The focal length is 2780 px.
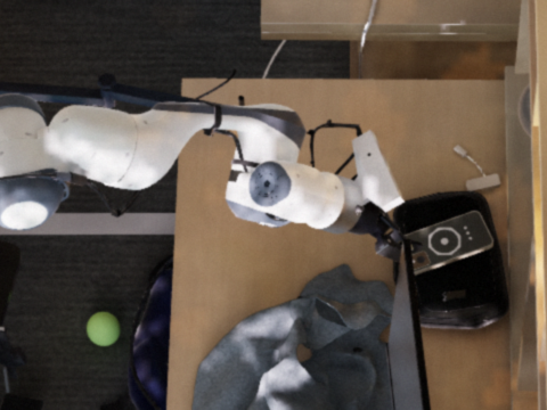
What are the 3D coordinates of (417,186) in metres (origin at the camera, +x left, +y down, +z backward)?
(-0.243, -0.032, -4.676)

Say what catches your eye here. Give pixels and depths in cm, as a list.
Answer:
- grey phone [466, 232]: 452.7 cm
- white adapter [492, 181]: 466.4 cm
- green ball [105, 326]: 530.7 cm

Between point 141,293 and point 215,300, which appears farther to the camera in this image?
point 141,293

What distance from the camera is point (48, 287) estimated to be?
5425 mm

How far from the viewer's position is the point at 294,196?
415.4 centimetres

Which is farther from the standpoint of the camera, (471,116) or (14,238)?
(14,238)

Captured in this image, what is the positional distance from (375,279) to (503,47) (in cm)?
58.8

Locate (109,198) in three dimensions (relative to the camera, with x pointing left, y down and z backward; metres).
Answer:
(0.325, -0.012, -5.527)

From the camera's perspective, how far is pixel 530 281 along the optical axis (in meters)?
4.151

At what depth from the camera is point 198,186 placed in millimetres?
4685

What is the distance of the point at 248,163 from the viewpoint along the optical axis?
4.237m

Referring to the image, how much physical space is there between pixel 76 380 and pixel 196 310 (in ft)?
2.665

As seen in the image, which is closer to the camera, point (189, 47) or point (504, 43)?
point (504, 43)

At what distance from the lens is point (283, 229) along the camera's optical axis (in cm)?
463.8

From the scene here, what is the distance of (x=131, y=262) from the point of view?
5.450 meters

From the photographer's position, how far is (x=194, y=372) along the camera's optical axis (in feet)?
14.767

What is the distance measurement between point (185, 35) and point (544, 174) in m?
2.050

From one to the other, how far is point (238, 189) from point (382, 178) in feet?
0.724
